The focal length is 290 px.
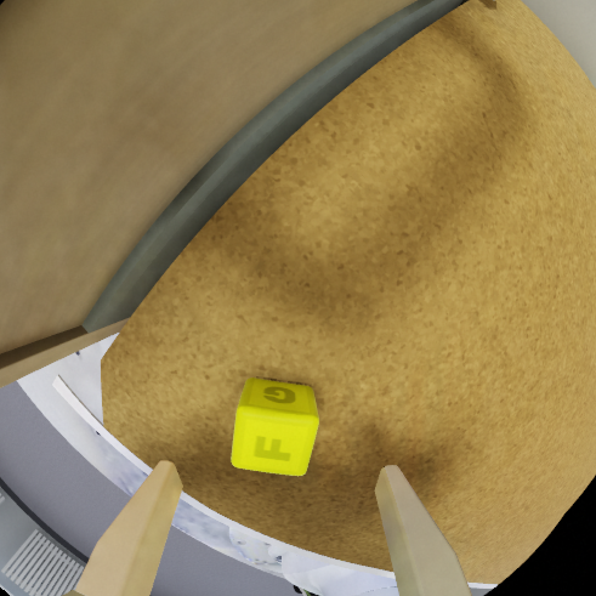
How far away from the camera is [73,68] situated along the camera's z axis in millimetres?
32

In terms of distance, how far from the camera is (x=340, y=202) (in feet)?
0.434

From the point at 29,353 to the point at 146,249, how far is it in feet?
0.241

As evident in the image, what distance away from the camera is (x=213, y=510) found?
0.512ft

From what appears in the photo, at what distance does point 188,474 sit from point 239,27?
216mm

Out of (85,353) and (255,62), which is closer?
(255,62)

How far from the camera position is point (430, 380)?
0.484ft

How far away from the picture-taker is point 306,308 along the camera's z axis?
0.456ft

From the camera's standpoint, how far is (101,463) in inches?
14.64

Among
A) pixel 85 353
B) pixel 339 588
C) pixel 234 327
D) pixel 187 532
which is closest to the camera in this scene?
pixel 234 327

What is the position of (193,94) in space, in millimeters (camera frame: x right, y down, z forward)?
(-32, -63, 71)

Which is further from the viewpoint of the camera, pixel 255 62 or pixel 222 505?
pixel 222 505

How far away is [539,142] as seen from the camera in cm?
13.0

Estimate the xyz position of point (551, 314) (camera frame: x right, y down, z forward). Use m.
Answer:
(0.173, 0.015, 0.147)

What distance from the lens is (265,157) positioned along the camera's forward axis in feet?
0.520

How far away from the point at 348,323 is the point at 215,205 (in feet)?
0.324

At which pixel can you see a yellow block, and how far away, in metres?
(273, 443), 0.111 metres

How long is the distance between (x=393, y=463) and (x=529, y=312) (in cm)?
12.7
